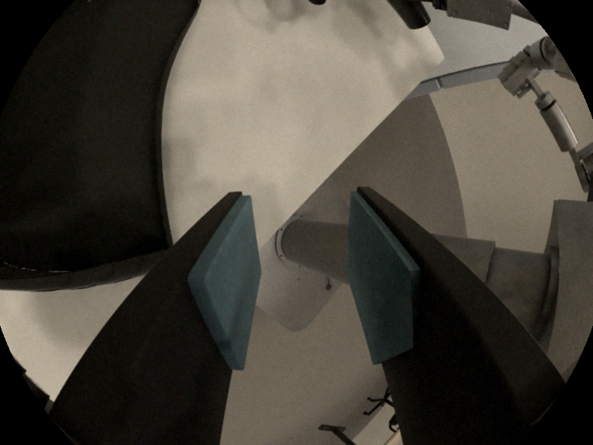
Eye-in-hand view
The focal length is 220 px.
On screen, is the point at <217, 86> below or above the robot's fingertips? above
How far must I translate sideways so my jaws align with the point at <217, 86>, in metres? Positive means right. -0.062
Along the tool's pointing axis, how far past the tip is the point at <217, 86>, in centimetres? 11.0
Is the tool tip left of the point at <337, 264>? yes
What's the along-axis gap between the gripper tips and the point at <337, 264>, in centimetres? 33.8
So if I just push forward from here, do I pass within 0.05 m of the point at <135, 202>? no
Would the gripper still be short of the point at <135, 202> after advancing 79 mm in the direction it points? no
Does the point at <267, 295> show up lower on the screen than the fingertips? yes
